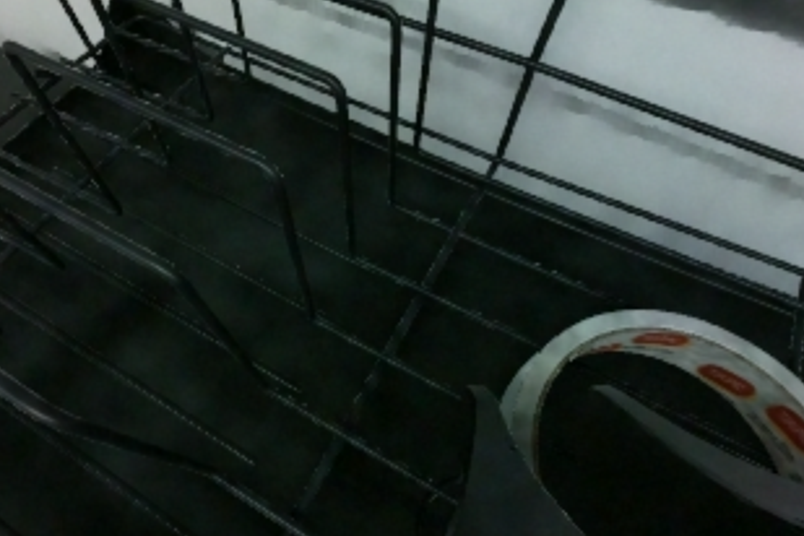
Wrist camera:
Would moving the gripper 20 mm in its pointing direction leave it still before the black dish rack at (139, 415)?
yes

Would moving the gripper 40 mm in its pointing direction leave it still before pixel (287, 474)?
no

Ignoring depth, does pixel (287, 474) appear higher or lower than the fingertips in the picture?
lower

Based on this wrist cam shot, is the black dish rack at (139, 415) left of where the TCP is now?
yes

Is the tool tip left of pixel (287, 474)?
no

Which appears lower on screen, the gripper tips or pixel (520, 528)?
pixel (520, 528)

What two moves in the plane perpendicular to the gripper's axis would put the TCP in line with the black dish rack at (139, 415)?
125 mm to the left and 27 mm down

